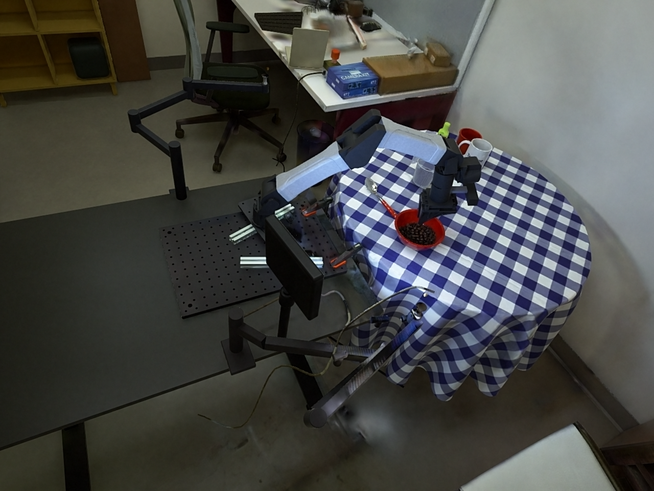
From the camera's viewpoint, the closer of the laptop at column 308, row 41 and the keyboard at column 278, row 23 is the laptop.
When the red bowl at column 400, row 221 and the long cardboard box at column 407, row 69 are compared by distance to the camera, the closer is the red bowl.
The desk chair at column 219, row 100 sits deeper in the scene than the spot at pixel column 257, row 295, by 1.22m.
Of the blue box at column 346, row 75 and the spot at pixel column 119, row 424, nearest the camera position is the spot at pixel column 119, row 424.
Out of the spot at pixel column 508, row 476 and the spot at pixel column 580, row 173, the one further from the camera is the spot at pixel column 580, row 173.
